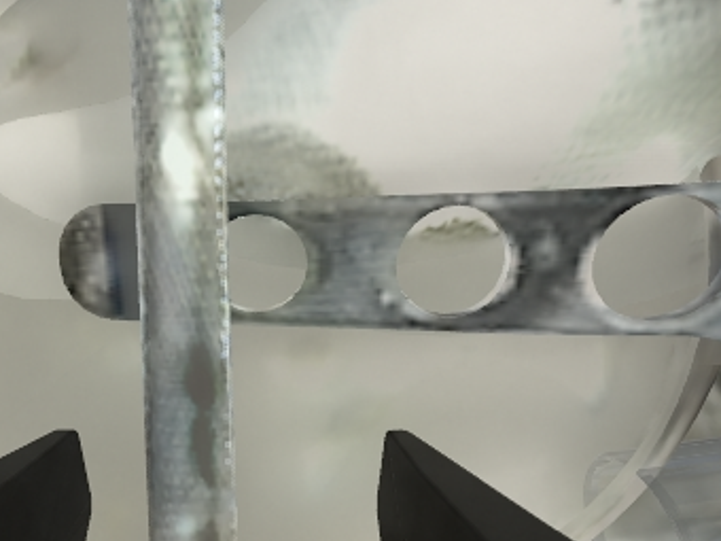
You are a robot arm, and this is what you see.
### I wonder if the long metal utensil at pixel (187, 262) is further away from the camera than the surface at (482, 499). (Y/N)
Y

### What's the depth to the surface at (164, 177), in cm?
~7.5 centimetres

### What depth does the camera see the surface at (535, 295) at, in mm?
~115 millimetres

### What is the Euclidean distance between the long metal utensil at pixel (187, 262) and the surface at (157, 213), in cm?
~0.7 centimetres

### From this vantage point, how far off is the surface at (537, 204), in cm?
~11.2 centimetres

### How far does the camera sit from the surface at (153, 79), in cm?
~7.4 centimetres

